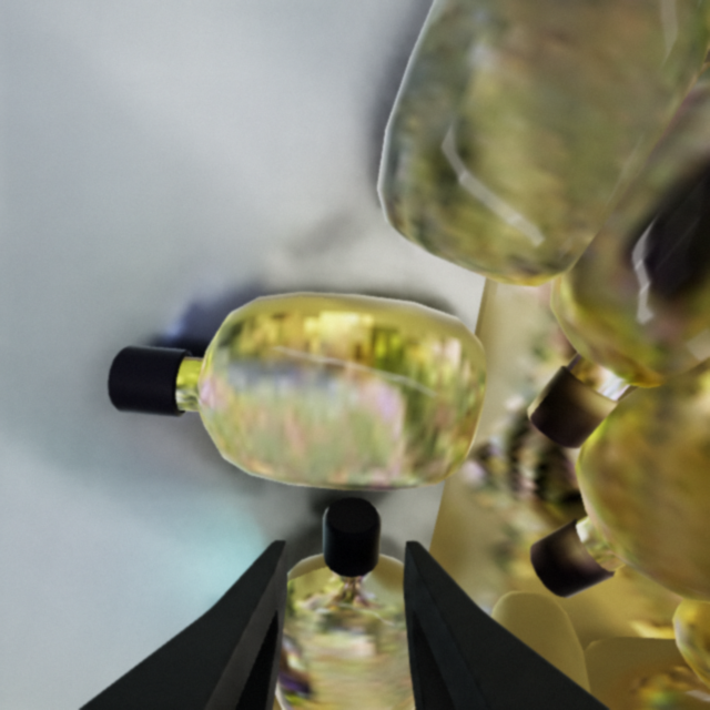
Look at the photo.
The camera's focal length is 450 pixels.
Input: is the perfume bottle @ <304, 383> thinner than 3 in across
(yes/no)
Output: Yes
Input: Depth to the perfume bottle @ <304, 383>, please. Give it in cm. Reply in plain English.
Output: In this image, the depth of the perfume bottle @ <304, 383> is roughly 9 cm.
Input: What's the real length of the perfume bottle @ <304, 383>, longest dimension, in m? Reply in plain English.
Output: The longest side of the perfume bottle @ <304, 383> is approximately 0.06 m.
